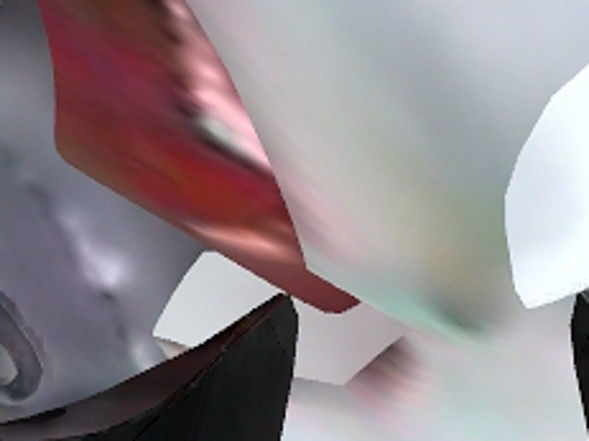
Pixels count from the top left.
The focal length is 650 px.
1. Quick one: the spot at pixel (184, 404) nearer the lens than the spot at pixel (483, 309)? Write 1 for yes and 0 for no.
1
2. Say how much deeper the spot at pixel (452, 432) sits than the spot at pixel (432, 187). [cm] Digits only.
5.9
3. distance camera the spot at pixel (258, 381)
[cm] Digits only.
12.7
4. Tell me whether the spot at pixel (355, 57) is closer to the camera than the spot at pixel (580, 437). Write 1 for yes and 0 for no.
1
